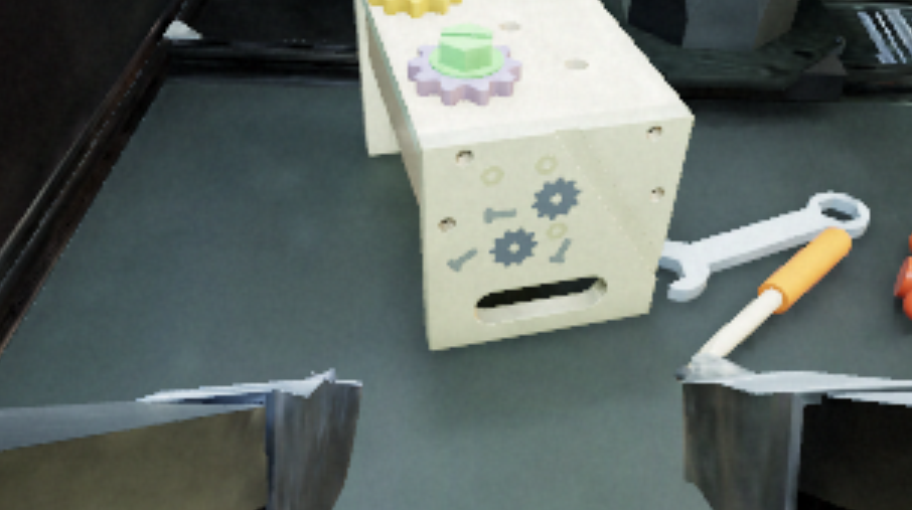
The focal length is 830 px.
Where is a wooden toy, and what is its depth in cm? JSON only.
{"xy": [608, 194], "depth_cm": 40.0}
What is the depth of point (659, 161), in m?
0.39
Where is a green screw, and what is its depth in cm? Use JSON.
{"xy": [466, 52], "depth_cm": 37.1}
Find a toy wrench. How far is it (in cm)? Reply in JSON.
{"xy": [798, 230], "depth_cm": 51.1}
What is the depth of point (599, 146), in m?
0.38
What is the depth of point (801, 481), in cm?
7.6
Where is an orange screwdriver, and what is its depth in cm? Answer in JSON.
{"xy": [798, 267], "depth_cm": 47.1}
